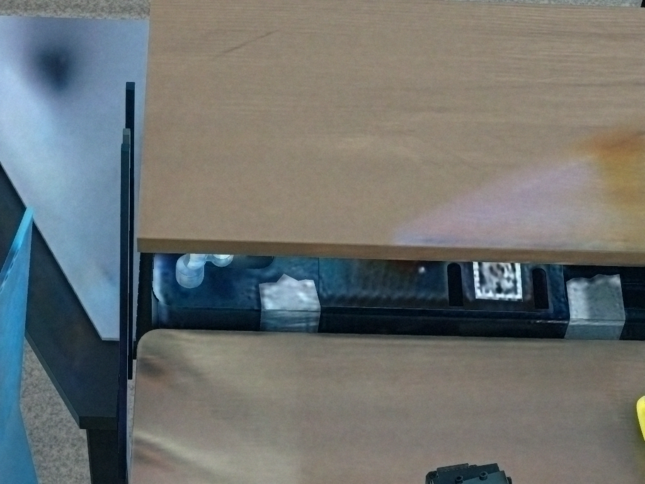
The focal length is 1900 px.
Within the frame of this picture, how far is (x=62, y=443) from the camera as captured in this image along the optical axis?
2.057 m

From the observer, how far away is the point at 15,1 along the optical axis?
7.907 ft

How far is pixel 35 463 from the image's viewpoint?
2042mm

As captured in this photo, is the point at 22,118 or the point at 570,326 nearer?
the point at 570,326

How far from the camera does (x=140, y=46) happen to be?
1.452 m

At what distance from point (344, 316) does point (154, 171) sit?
0.533 ft

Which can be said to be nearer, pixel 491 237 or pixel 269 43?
pixel 491 237

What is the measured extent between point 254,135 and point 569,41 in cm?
23.5

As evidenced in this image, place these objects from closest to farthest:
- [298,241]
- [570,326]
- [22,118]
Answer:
[298,241] → [570,326] → [22,118]

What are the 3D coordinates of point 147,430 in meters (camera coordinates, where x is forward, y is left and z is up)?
(1.236, 0.114, -0.123)

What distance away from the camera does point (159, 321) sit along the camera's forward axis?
128.6cm

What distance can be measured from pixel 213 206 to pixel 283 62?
5.11 inches

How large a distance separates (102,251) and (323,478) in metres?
0.245

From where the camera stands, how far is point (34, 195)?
1.368 m

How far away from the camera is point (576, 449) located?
1247mm

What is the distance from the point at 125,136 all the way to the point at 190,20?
0.161 metres

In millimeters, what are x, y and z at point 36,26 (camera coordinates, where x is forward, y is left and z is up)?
(1458, 220, 166)

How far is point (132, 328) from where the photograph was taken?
1.266 metres

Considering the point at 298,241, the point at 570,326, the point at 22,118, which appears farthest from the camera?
the point at 22,118

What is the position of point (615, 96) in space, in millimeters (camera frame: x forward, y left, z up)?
(1288, -199, 99)

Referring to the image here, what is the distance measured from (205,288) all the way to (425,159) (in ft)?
0.562

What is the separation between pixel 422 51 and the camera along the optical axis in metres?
1.300
